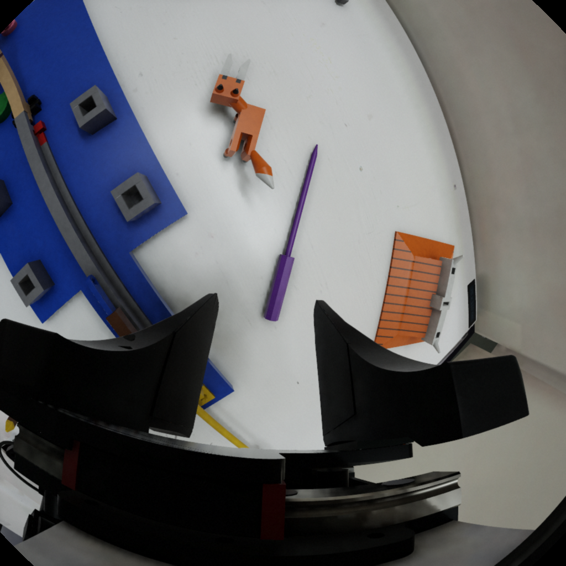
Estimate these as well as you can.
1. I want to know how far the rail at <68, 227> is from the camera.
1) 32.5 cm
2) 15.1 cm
2
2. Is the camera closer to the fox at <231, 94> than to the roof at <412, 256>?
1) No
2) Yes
2
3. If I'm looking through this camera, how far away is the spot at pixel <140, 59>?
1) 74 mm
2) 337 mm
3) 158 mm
3
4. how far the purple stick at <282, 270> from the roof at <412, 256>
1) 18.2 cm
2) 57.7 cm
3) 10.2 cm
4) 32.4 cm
1
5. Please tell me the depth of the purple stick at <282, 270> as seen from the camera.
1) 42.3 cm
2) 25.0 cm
2
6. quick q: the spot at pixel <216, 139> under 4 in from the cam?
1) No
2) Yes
1
